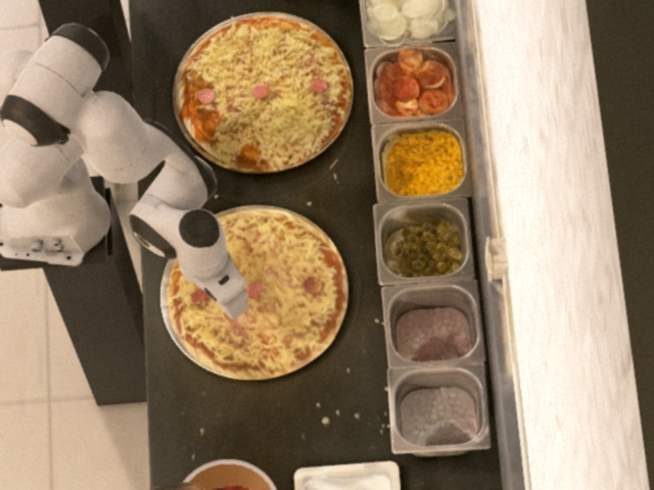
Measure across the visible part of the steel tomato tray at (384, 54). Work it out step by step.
Real size ≈ 17.7 cm
Edges: (366, 87), (459, 79)
Size in pixels = √((459 - 366)² + (87 - 79)²) = 93 px
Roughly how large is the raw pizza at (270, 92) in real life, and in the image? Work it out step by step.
Real size ≈ 33.0 cm
Edges: (179, 92), (348, 92)
Size in pixels = 348 - 179 = 169 px
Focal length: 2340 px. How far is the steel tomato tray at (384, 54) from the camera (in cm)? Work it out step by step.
Distance = focal length · real size / size in pixels = 2340 · 17.7 / 93 = 445.4 cm
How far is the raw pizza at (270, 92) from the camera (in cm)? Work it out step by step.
Distance = focal length · real size / size in pixels = 2340 · 33.0 / 169 = 456.9 cm
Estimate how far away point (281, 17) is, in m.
4.62
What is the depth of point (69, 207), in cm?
427.5
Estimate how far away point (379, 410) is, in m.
4.31
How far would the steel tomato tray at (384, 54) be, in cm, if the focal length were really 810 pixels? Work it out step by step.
Distance = focal length · real size / size in pixels = 810 · 17.7 / 93 = 154.2 cm
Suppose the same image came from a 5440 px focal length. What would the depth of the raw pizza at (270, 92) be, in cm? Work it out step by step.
Distance = focal length · real size / size in pixels = 5440 · 33.0 / 169 = 1062.2 cm
